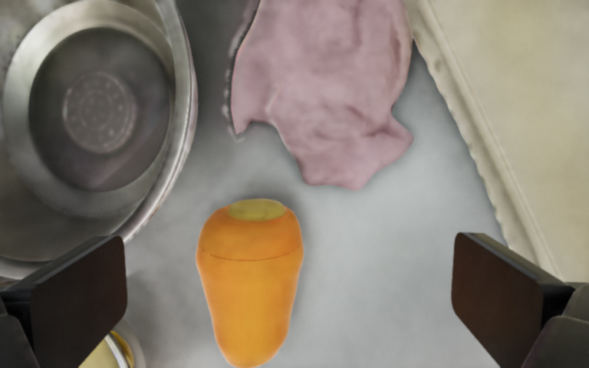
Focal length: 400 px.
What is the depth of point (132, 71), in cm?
31.1
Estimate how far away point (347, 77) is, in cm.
26.5
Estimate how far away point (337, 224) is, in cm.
30.6
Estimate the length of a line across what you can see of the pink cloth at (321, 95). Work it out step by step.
Real size ≈ 12.7 cm
Edges: (231, 95), (399, 95)
Size in pixels = 399 - 231 = 168 px
